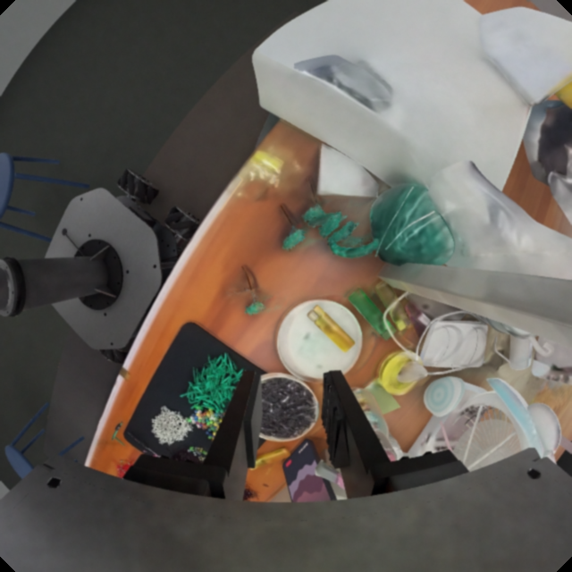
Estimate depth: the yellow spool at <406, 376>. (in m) about 0.35 m
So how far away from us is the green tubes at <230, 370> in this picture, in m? about 0.37 m
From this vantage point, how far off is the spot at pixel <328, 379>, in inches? about 5 in
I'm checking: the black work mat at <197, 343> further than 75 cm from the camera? no
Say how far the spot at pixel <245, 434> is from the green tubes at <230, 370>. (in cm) about 29 cm
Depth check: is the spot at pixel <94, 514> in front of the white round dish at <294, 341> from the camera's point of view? yes
